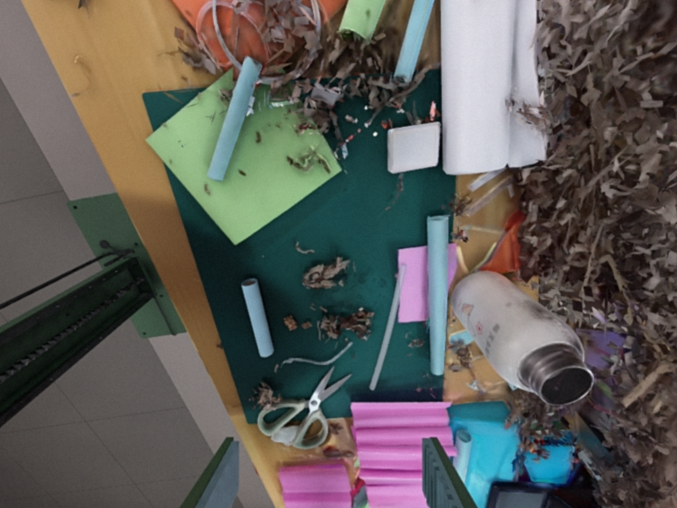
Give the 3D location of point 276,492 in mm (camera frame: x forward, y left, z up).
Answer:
(502, 113, -430)

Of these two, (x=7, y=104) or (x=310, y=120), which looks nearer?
(x=310, y=120)

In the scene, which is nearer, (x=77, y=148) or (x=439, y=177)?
(x=439, y=177)

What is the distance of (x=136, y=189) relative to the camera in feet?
0.909

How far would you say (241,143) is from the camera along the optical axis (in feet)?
0.833

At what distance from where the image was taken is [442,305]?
1.016 ft

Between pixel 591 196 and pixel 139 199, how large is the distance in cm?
45.0

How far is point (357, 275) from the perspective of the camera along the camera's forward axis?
0.317 metres

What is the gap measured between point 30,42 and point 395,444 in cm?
149.0

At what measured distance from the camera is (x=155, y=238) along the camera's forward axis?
0.300 m

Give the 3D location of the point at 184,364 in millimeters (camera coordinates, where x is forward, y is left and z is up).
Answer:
(1366, 777, -546)

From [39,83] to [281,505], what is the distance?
1.415 metres

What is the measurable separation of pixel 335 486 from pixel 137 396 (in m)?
1.520

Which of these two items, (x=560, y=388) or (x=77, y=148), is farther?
(x=77, y=148)

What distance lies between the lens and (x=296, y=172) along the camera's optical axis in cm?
26.5

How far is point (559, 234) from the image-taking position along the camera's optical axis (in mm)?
264

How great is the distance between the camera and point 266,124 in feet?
0.811
